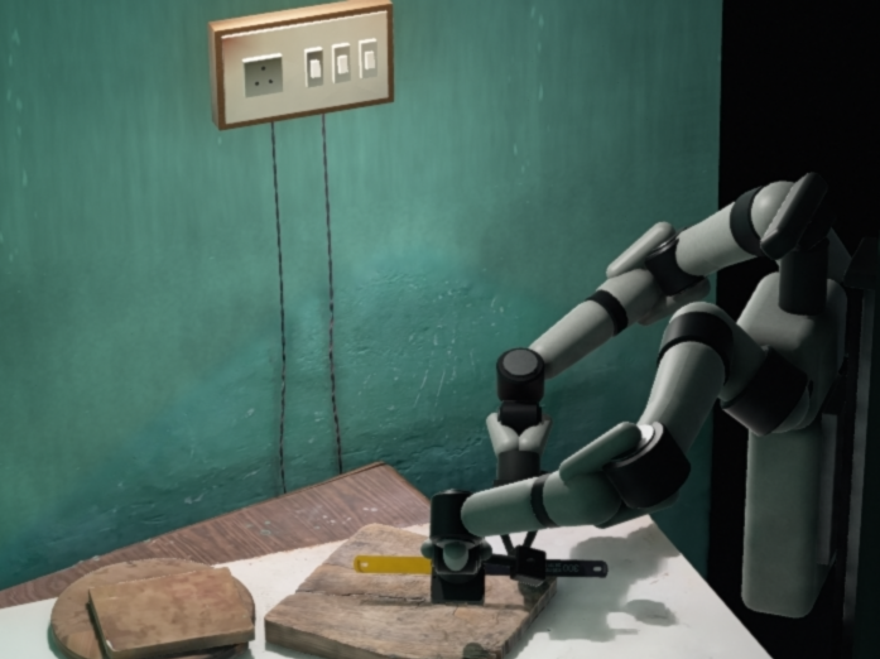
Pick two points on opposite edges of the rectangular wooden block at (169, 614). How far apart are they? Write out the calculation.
Real span ≈ 19.2 cm
Edge pixels: (97, 626), (243, 602)
Apparent span = √((243 - 97)² + (626 - 602)²) = 148 px
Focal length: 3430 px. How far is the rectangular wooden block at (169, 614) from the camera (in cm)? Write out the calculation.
Distance from the camera = focal length × real span / apparent span = 3430 × 19.2 / 148 = 445.0 cm
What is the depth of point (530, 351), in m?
4.516
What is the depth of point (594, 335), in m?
4.548
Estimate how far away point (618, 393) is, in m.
4.925
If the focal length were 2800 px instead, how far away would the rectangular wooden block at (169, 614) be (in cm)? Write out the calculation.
Distance from the camera = focal length × real span / apparent span = 2800 × 19.2 / 148 = 363.2 cm
